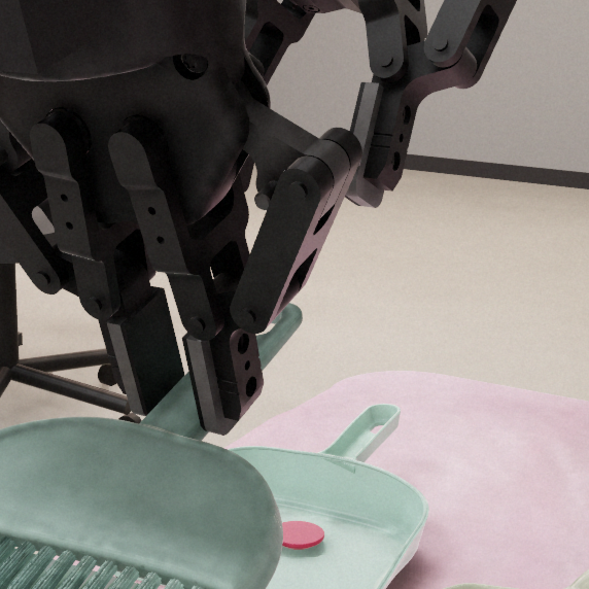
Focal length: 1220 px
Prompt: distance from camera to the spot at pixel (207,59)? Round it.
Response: Close to 30cm.

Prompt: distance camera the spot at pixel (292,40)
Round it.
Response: 45cm or so.

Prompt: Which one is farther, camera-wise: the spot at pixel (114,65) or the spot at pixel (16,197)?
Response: The spot at pixel (16,197) is the more distant one.

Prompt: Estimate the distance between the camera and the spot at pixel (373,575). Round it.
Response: Somewhere near 63cm.

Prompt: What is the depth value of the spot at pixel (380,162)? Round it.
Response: It's roughly 40cm from the lens.

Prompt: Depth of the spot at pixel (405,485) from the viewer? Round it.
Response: It's roughly 67cm from the lens.

